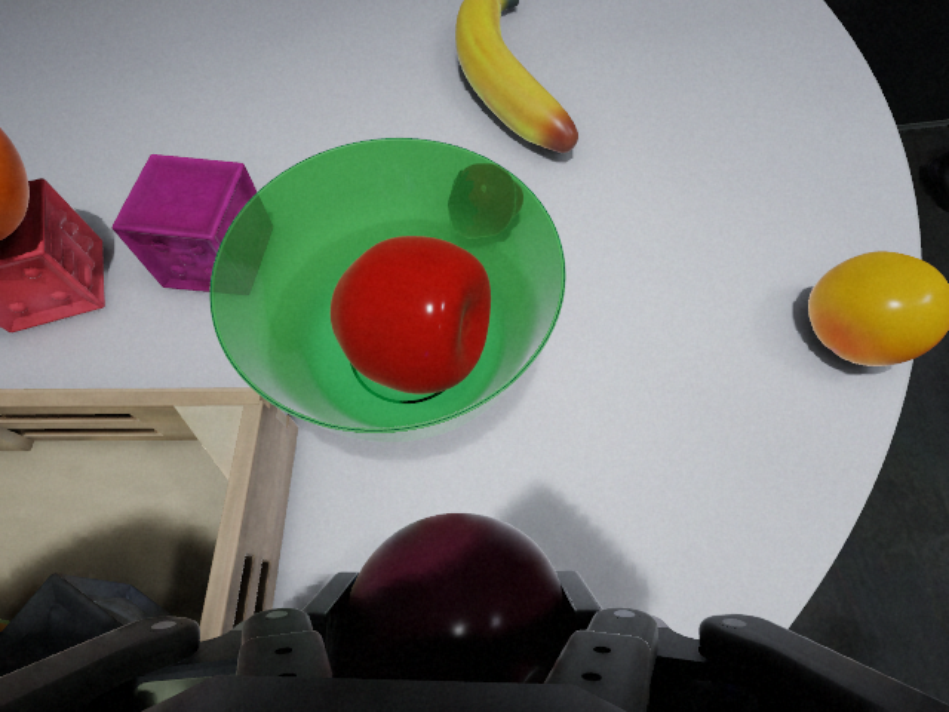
Input: What is the forward (approach-axis) distance from the jaw tips to the yellow banana at pixel (501, 88)?
Output: 18.1 centimetres
Input: How much more must the gripper move forward for its fingers to be level with the red apple?
Output: 7.9 centimetres
Input: Work out how far the gripper fingertips are from the yellow peach.
Output: 25.4 centimetres
Input: Where is the yellow banana at pixel (501, 88) vertically relative to where my hand is pointing, in the wrist camera image?
Output: 27.6 centimetres up
Input: For alignment with the red apple, what lateral step should the arm take?
Output: 2.2 centimetres left
Input: Which way is the yellow banana at pixel (501, 88) from the fingertips, left or right, and how far?
Output: 2.3 centimetres right
